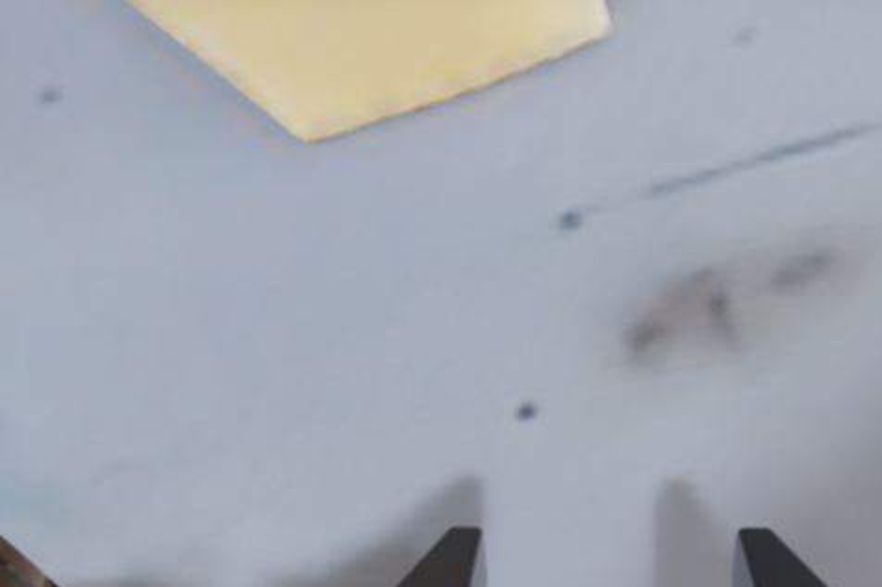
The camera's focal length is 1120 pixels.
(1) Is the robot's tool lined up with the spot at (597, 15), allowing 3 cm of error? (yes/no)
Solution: no
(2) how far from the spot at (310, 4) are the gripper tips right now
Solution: 7.8 cm
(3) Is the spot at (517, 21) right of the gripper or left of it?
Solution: left
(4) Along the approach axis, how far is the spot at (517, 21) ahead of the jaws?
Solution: 4.2 cm
